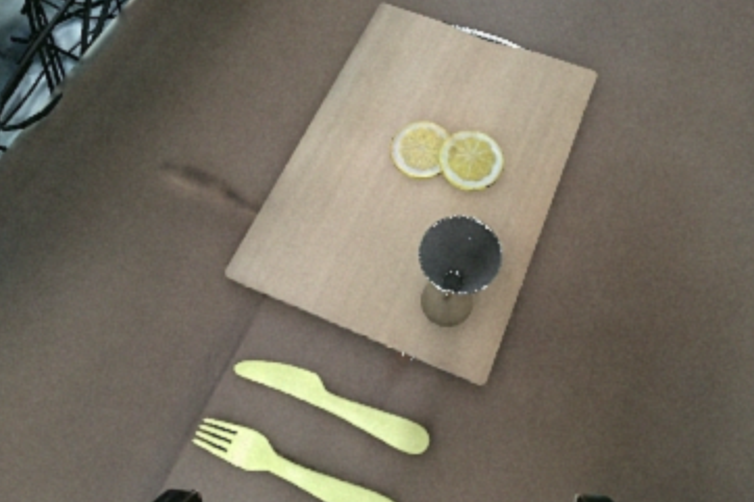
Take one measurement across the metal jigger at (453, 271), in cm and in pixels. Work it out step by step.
Physical span ≈ 4.5 cm
Edges: (422, 271), (499, 271)
Apparent span = 499 - 422 = 77 px
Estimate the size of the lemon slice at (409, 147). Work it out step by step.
Physical span ≈ 4.5 cm
Edges: (391, 143), (439, 154)
Apparent span = √((439 - 391)² + (154 - 143)²) = 49 px
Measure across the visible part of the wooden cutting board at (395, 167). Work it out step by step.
Physical span ≈ 23.8 cm
Edges: (306, 130), (541, 230)
Apparent span = √((541 - 306)² + (230 - 130)²) = 255 px
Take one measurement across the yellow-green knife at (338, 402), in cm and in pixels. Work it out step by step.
Physical span ≈ 16.2 cm
Edges: (247, 360), (428, 444)
Apparent span = √((428 - 247)² + (444 - 360)²) = 200 px
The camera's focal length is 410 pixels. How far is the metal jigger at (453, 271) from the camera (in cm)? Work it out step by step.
Depth = focal length × physical span / apparent span = 410 × 4.5 / 77 = 24.0 cm
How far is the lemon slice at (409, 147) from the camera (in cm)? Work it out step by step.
Depth = focal length × physical span / apparent span = 410 × 4.5 / 49 = 37.7 cm
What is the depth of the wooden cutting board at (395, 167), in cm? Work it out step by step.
Depth = focal length × physical span / apparent span = 410 × 23.8 / 255 = 38.3 cm
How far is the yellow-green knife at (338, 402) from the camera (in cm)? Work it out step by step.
Depth = focal length × physical span / apparent span = 410 × 16.2 / 200 = 33.2 cm
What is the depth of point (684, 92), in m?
0.415
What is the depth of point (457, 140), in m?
0.375
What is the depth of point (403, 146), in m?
0.378
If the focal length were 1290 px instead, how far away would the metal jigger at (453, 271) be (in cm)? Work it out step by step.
Depth = focal length × physical span / apparent span = 1290 × 4.5 / 77 = 75.4 cm
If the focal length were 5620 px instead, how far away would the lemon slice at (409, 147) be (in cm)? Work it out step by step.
Depth = focal length × physical span / apparent span = 5620 × 4.5 / 49 = 516.1 cm
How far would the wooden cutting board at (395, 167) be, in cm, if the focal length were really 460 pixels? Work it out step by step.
Depth = focal length × physical span / apparent span = 460 × 23.8 / 255 = 42.9 cm
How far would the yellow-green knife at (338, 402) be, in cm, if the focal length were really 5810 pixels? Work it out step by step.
Depth = focal length × physical span / apparent span = 5810 × 16.2 / 200 = 470.6 cm
